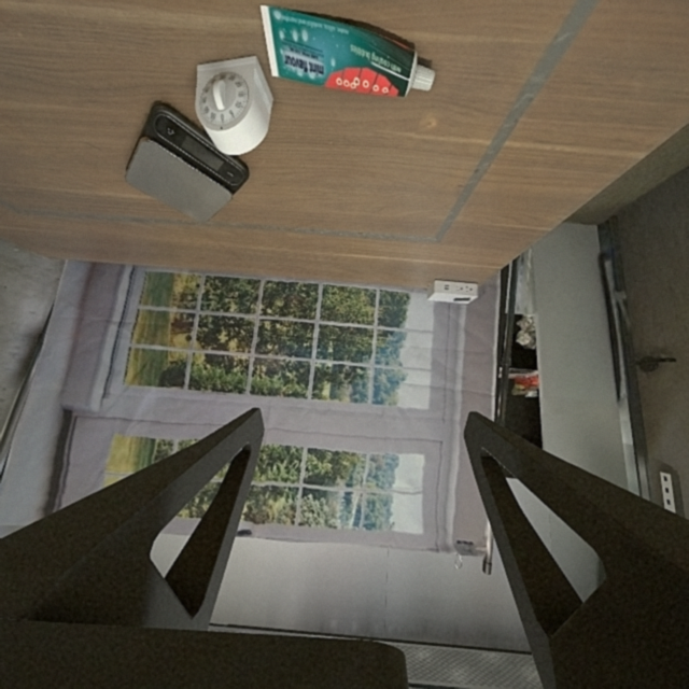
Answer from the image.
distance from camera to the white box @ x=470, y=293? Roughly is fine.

Around 81 centimeters.

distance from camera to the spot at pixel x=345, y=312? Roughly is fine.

Around 89 centimeters.

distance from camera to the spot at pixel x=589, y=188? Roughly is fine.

Around 45 centimeters.

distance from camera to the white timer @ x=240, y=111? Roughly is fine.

Around 30 centimeters.

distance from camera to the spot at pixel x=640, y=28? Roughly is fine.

Around 26 centimeters.

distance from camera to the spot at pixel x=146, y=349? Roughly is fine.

Around 85 centimeters.

